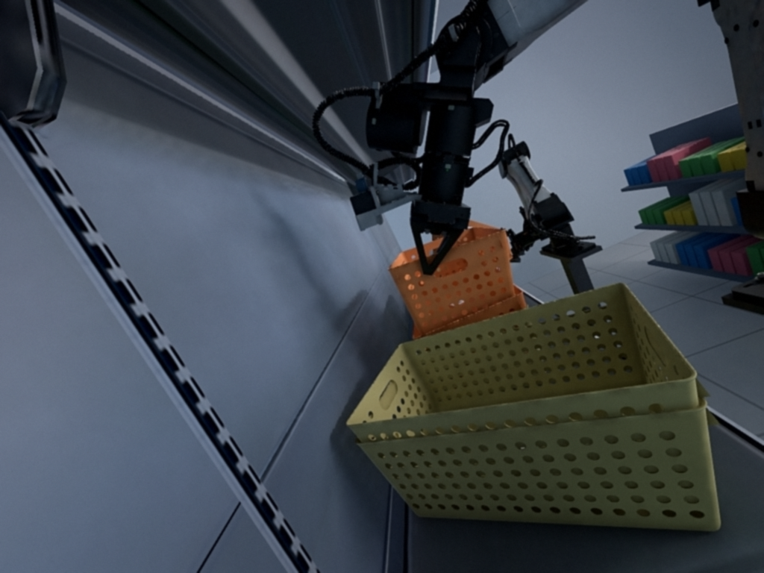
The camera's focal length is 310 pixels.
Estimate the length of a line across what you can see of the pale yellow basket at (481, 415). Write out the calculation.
Real size ≈ 29.2 cm
Opposite edges: (379, 373), (673, 344)
Size in pixels = √((673 − 379)² + (373 − 344)²) = 295 px
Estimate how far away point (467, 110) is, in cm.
33.9
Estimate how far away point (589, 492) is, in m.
0.240
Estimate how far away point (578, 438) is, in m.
0.222
